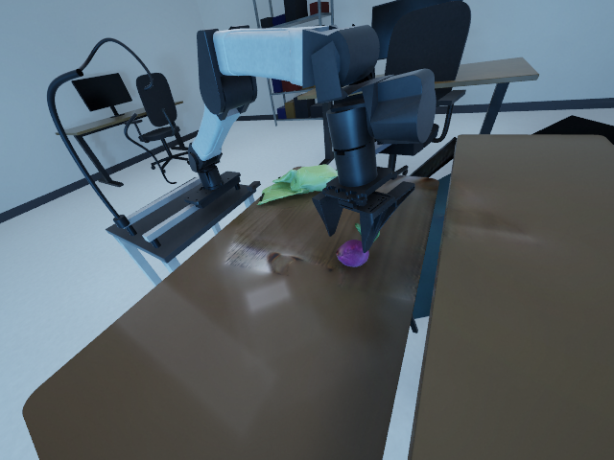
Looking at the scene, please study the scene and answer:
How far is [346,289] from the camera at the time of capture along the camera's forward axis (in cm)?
38.2

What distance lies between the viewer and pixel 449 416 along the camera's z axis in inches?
6.66

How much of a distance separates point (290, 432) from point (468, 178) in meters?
0.453

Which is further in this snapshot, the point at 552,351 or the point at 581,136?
the point at 581,136

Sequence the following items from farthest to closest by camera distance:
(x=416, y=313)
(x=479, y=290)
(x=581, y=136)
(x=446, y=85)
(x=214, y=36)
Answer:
1. (x=446, y=85)
2. (x=416, y=313)
3. (x=581, y=136)
4. (x=214, y=36)
5. (x=479, y=290)

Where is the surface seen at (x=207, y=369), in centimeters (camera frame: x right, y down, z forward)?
(-14.0, 19.3, 29.7)

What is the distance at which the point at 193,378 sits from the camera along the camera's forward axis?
289mm

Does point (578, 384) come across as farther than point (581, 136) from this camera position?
No

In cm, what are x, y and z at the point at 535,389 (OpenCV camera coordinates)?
(16.0, 11.4, 18.0)

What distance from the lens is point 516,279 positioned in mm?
252

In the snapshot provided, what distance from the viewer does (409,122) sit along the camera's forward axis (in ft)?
0.804

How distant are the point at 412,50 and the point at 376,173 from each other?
1.772 m

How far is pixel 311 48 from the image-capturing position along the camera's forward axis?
0.258 metres

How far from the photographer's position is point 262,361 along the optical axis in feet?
0.989

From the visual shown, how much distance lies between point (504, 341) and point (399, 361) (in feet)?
0.405

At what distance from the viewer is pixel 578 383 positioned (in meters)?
0.181

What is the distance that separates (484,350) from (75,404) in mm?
481
